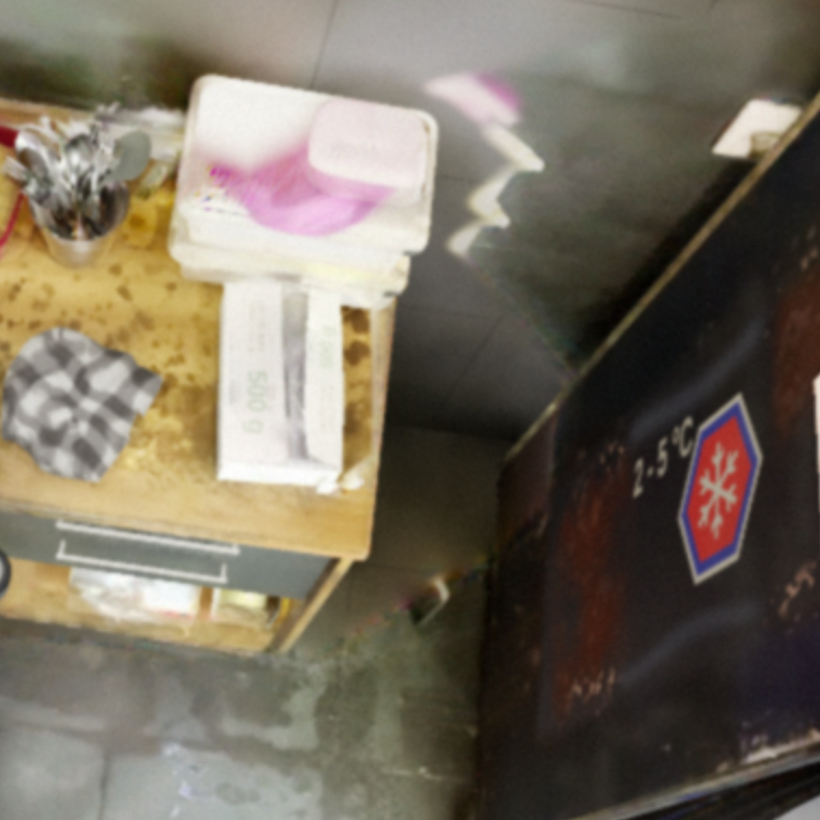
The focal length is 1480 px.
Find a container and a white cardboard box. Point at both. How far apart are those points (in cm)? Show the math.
Container: pixel (231, 198), depth ≈ 178.6 cm
White cardboard box: pixel (272, 402), depth ≈ 187.8 cm
Difference in the image plane ≈ 24.6 cm
Depth difference = 187.8 - 178.6 = 9.2 cm
Straight-line distance = √(difference in the image plane² + depth difference²) = √(24.6² + 9.2²) = 26.3 cm
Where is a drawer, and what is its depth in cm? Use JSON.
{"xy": [68, 556], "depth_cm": 207.1}
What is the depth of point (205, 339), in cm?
197.5
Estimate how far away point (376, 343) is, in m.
2.004
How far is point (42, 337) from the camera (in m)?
1.881
